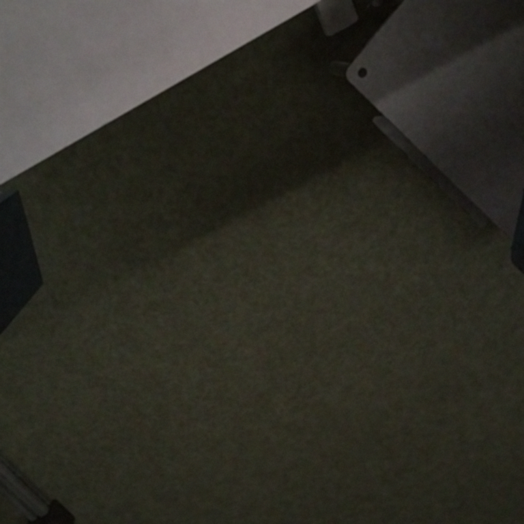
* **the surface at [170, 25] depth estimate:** 0.333 m.
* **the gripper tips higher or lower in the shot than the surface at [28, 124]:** Lower.
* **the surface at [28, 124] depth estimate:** 0.348 m.
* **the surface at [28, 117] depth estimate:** 0.346 m.
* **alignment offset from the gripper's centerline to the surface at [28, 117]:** 0.166 m to the left, then 0.023 m down.
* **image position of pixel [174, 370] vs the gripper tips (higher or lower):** Lower.
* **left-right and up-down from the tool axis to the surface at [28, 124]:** 0.167 m to the left, then 0.028 m down.
